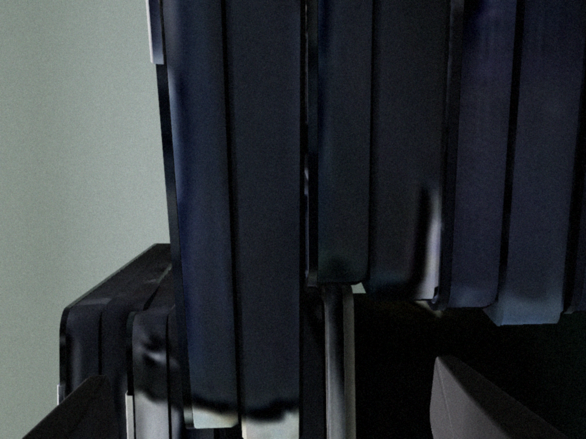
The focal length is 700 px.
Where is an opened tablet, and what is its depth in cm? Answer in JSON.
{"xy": [217, 175], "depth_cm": 13.3}
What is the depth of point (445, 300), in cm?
14.4
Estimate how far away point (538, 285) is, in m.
0.14
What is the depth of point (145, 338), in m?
0.21
